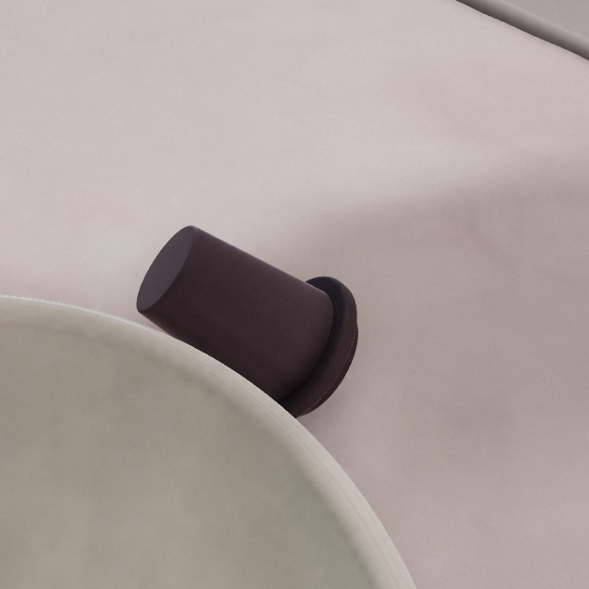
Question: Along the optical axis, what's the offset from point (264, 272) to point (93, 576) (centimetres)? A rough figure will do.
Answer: -4

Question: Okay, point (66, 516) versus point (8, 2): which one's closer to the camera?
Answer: point (66, 516)

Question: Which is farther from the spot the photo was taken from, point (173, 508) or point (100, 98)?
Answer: point (100, 98)

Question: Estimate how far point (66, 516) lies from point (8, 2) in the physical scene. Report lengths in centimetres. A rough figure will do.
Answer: 30

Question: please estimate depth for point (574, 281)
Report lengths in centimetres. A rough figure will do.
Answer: 22

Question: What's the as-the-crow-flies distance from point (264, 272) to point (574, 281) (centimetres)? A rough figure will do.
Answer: 12

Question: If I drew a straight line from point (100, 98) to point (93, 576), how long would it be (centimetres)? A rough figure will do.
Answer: 21

